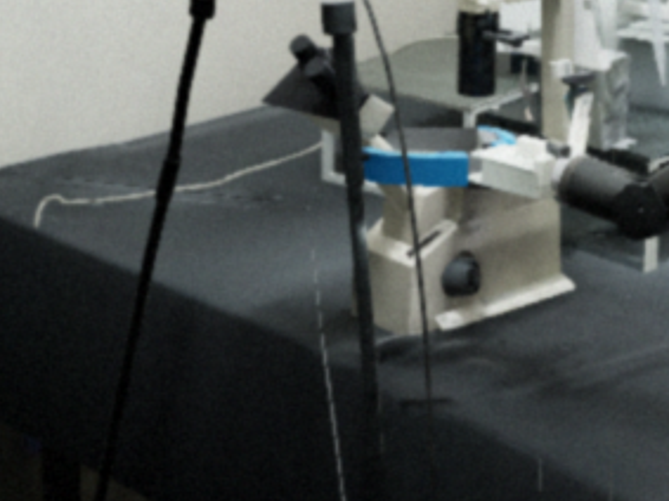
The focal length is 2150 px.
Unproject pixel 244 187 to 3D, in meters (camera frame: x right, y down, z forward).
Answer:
(-0.124, -0.087, 2.982)

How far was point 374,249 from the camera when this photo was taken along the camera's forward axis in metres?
2.492

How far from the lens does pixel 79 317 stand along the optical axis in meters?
2.782

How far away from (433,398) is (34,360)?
0.753 metres

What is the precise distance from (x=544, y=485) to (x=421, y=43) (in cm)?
107.9

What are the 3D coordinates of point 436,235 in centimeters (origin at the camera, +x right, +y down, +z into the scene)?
(11.7, -1.8, 247.3)

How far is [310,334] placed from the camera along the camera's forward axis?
8.170 feet

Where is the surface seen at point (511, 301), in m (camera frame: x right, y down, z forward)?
(0.211, 0.061, 2.557)

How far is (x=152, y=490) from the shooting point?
2747mm

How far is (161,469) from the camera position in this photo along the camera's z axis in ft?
8.929

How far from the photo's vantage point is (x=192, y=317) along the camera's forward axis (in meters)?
2.605

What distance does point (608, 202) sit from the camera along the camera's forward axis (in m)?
2.194

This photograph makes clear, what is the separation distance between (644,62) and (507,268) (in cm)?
40.2

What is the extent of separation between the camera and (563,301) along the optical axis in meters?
2.589

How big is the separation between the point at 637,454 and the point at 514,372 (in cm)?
23.2

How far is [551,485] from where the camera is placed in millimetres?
2177
